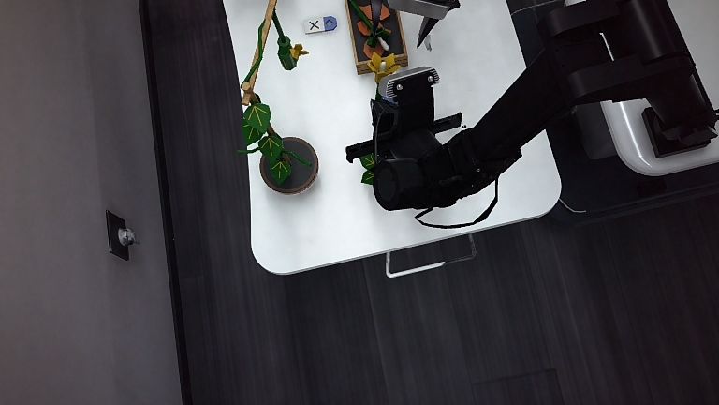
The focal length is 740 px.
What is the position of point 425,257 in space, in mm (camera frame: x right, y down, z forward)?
(155, 129, 1740)

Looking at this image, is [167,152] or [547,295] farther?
[167,152]

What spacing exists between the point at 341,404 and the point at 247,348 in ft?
0.830

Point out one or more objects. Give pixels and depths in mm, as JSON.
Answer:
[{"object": "tag", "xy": [310, 27], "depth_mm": 1177}, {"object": "climbing potted plant", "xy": [284, 158], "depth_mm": 1031}]

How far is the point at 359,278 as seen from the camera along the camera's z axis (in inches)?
68.46

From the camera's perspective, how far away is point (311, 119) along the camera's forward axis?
1.140 m

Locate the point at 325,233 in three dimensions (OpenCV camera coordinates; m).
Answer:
(-0.050, 0.046, 1.090)

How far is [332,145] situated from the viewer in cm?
112.6

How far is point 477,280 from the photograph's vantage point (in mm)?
1715

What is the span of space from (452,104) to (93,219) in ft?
2.262

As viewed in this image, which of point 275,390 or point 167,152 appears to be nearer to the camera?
point 275,390

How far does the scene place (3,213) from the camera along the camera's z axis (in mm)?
1036

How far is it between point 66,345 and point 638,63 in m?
0.929

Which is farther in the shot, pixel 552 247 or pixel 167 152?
pixel 167 152

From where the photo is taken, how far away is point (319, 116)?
114.1 centimetres

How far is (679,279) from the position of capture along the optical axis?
1.680m

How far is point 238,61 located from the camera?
1.177 meters

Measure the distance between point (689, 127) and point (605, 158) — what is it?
0.764 m
